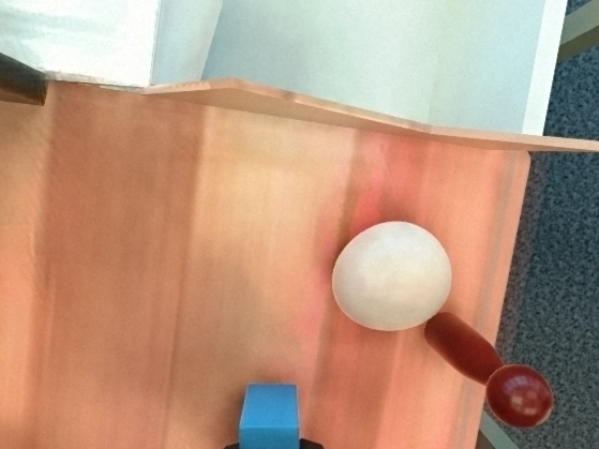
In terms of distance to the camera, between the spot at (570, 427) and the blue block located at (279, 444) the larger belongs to the spot at (570, 427).
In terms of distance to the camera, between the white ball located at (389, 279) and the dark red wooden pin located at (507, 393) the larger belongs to the white ball.
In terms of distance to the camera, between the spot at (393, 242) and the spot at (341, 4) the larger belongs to the spot at (341, 4).
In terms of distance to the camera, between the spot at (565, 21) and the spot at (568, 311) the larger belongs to the spot at (568, 311).
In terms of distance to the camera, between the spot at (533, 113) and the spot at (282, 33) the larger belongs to the spot at (282, 33).
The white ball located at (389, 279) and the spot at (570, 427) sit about 0.793 meters from each other.
